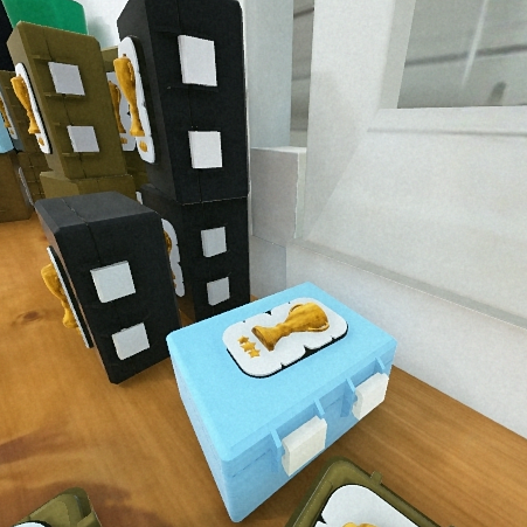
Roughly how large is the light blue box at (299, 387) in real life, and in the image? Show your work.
True size ≈ 11.8 cm
Opposite edges: (195, 431), (395, 348)
Apparent size = √((395 − 195)² + (431 − 348)²) = 217 px
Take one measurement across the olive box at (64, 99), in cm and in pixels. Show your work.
True size ≈ 7.7 cm
Opposite edges: (25, 108), (109, 90)
Apparent size = √((109 − 25)² + (108 − 90)²) = 86 px
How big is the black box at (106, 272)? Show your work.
True size ≈ 13.9 cm
Opposite edges: (91, 193), (127, 379)
Apparent size = √((127 − 91)² + (379 − 193)²) = 189 px
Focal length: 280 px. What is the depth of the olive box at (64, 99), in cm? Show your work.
Depth = focal length × true size ÷ apparent size = 280 × 7.7 ÷ 86 = 25.1 cm
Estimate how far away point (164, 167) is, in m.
0.20
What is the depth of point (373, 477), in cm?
11.5
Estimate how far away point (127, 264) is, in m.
0.17
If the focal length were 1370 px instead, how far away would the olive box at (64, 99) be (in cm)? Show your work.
Depth = focal length × true size ÷ apparent size = 1370 × 7.7 ÷ 86 = 122.7 cm
